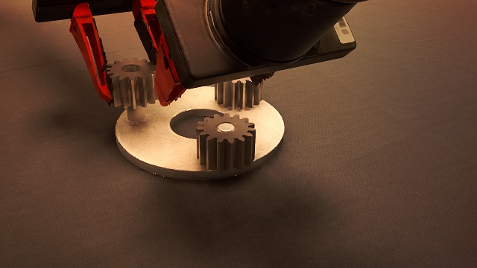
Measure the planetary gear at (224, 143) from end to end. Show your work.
Physical size: about 4.2 cm
Edge pixels: (196, 143), (255, 143)
Size in the image = 255 - 196 = 59 px
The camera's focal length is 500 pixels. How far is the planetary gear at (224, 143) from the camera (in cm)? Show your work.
Depth = focal length * physical size / size in the image = 500 * 4.2 / 59 = 35.6 cm
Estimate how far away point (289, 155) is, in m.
0.39
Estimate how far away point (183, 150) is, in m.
0.38
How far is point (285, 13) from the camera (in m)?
0.22
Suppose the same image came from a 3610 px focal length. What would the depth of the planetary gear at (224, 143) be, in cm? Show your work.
Depth = focal length * physical size / size in the image = 3610 * 4.2 / 59 = 257.0 cm
